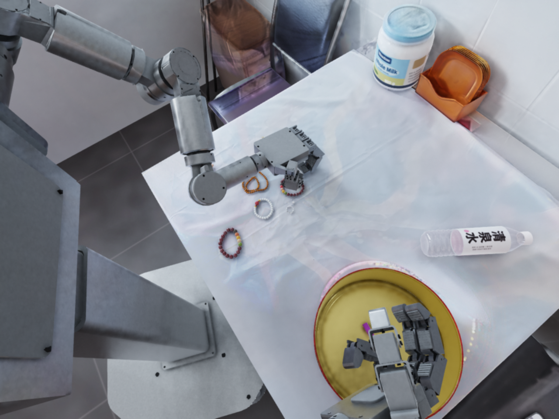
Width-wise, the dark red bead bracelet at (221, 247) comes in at 6 cm.
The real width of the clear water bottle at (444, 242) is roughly 6 cm.
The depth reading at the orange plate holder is 92 cm.
